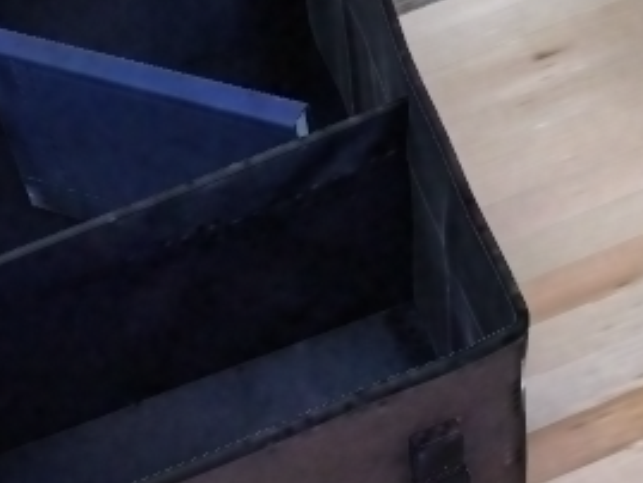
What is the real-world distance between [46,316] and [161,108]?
0.144m

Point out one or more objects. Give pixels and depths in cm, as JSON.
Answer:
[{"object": "storage box", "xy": [204, 338], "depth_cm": 86.4}]

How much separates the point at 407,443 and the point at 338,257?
0.631 ft

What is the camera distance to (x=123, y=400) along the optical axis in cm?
87.9

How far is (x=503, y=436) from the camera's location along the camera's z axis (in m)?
0.710

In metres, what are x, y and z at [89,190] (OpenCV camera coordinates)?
(-0.144, -0.032, 0.959)

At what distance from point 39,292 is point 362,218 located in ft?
0.594

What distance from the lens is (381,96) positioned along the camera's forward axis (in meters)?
0.880

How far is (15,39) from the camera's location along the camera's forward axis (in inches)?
35.21

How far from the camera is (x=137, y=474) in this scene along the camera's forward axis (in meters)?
0.853

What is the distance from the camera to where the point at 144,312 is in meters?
0.822

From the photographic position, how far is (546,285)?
936mm

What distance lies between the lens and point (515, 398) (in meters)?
0.696

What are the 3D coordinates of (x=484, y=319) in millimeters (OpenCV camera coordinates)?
(74, 36, 722)

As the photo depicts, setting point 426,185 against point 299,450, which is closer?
point 299,450

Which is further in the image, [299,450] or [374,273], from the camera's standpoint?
[374,273]

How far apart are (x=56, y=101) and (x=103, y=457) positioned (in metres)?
0.211

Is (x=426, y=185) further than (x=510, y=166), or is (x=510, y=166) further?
(x=510, y=166)
